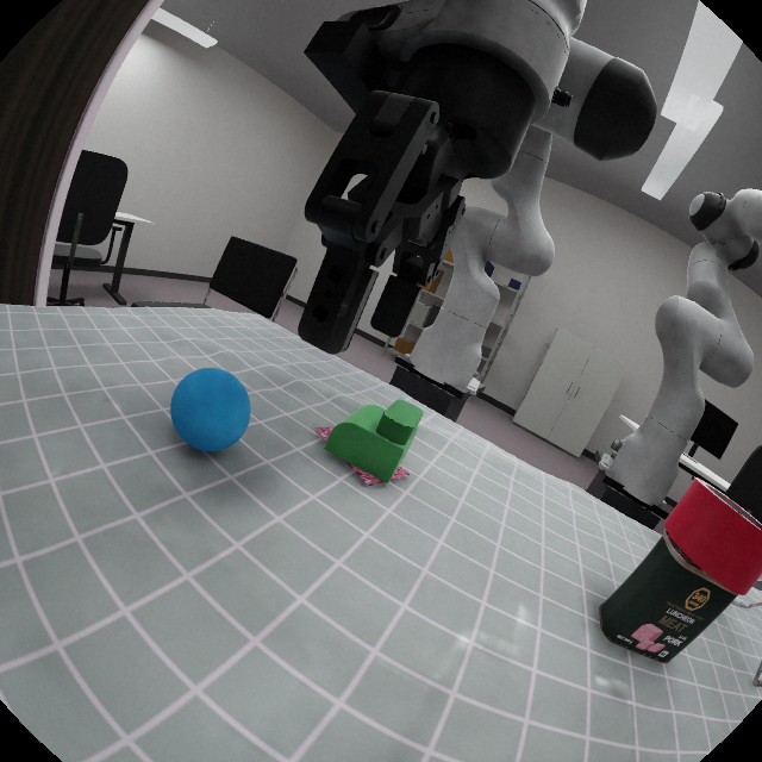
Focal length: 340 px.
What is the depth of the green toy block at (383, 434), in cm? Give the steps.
Physical size ≈ 5.9 cm
Opposite edges: (348, 416), (408, 448)
Apparent size = √((408 − 348)² + (448 − 416)²) = 68 px
Depth = focal length × physical size / apparent size = 340 × 5.9 / 68 = 29.5 cm
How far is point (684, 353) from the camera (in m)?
0.45
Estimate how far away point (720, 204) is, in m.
0.40
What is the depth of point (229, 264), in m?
1.43
